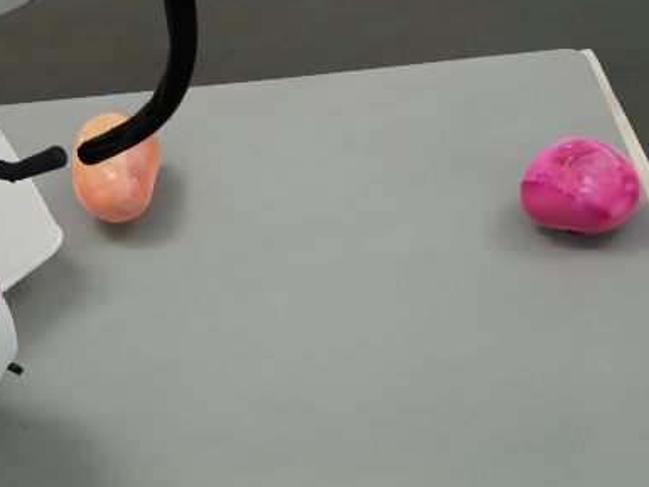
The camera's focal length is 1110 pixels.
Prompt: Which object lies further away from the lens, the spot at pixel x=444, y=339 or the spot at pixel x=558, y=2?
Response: the spot at pixel x=558, y=2

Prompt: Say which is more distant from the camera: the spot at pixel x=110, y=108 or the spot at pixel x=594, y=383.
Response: the spot at pixel x=110, y=108

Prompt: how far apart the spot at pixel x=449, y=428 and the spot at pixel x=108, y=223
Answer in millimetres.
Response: 351 millimetres

